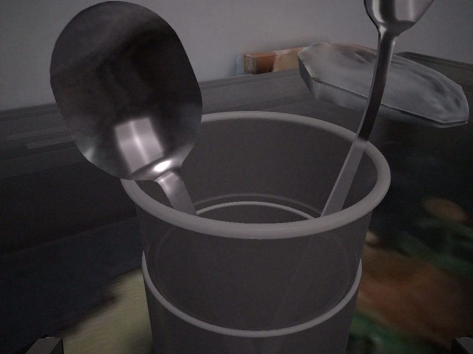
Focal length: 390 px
Operator: What's the offset between my fingertips and the spot at [428, 116], per axis of my own frame?
Robot: right: 21.3 centimeters; up: 6.5 centimeters; forward: 32.8 centimeters
Operator: what's the in-plane offset to the spot at [421, 103] from the tool tip's line
Robot: right: 21.1 centimeters; up: 7.9 centimeters
Operator: Determine the left-right offset of the spot at [425, 9] from the fingertips.
Robot: right: 5.4 centimeters
Operator: Which direction, up or down in its own view, must the hand go to point right at the spot at [425, 9]?
Robot: up
Operator: What's the forward offset of the spot at [421, 103] from the fingertips along the tool axis?
Robot: 34.6 centimeters
Operator: How far should the end effector advance along its axis to be level with the spot at [425, 9]?
Robot: 0.9 centimeters
